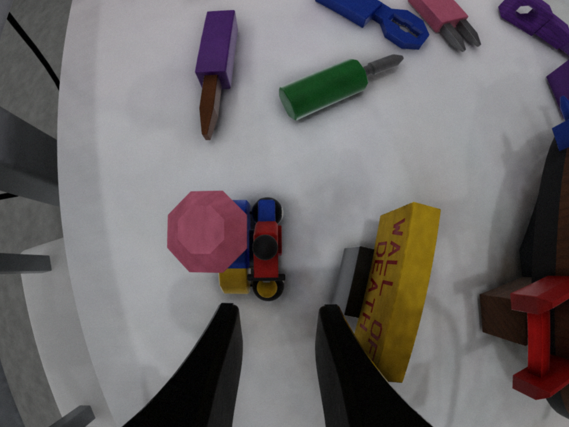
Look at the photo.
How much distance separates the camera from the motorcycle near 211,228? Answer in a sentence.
The motorcycle near 211,228 appears at a camera distance of 6.8 cm.
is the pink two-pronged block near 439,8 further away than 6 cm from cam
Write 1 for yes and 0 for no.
1
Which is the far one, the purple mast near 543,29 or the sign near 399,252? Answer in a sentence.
Given the purple mast near 543,29 and the sign near 399,252, the farther one from the lens is the purple mast.
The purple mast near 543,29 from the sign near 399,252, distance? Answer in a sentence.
The estimated distance from the sign near 399,252 to the purple mast near 543,29 is 24.7 cm.
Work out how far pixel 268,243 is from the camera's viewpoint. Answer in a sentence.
In this image, the depth of pixel 268,243 is roughly 10.2 cm.
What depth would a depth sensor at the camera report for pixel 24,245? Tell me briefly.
The distance between the lens and pixel 24,245 is 85.5 cm.
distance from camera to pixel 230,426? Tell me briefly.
The range from the camera to pixel 230,426 is 7.7 cm.
